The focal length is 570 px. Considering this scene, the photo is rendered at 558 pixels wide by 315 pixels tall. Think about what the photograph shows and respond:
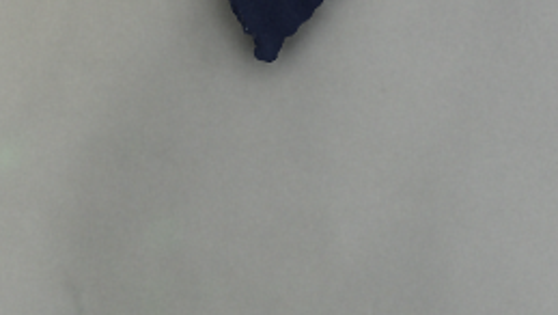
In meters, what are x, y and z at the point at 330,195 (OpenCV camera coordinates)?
(0.016, 0.012, 0.180)

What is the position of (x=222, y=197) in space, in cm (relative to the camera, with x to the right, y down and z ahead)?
(-1.8, 1.2, 17.5)

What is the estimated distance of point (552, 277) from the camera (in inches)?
7.33

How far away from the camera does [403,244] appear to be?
18.1 cm

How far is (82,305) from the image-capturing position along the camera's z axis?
16.3 centimetres

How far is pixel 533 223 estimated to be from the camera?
188 mm

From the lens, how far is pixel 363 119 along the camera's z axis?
0.186m

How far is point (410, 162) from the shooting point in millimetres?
186

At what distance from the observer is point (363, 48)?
19.0 cm

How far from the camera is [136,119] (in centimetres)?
17.5

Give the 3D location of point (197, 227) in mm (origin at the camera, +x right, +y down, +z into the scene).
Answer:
(-25, 21, 172)

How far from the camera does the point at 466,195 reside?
0.187 meters
